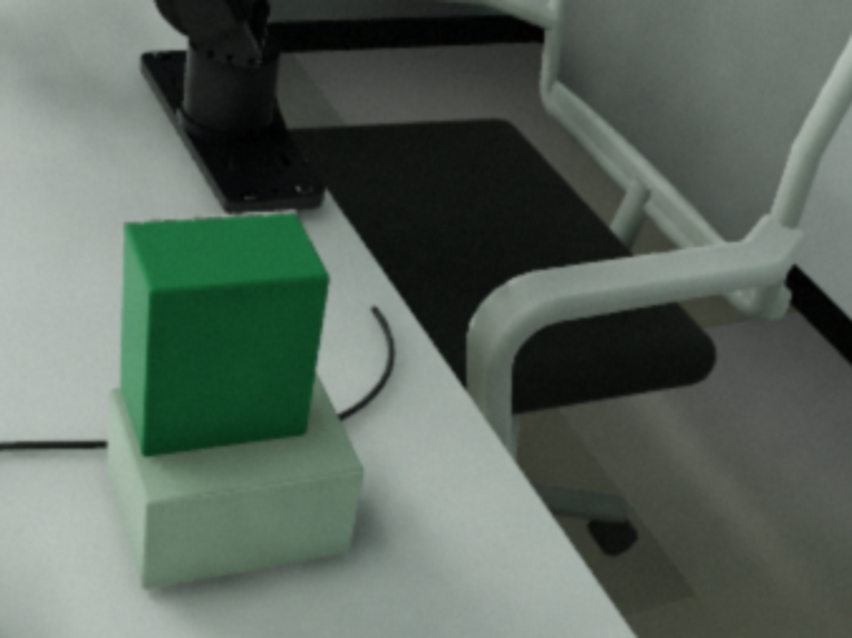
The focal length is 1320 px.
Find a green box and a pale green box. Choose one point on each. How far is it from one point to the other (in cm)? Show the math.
Green box: pixel (228, 341), depth ≈ 57.8 cm
Pale green box: pixel (248, 490), depth ≈ 60.6 cm
Gap across the image ≈ 6.6 cm
Depth gap = 60.6 - 57.8 = 2.8 cm
Total distance = √(gap across the image² + depth gap²) = √(6.6² + 2.8²) = 7.2 cm
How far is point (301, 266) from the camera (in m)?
0.58
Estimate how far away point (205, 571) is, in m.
0.63
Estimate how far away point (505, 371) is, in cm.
106.8
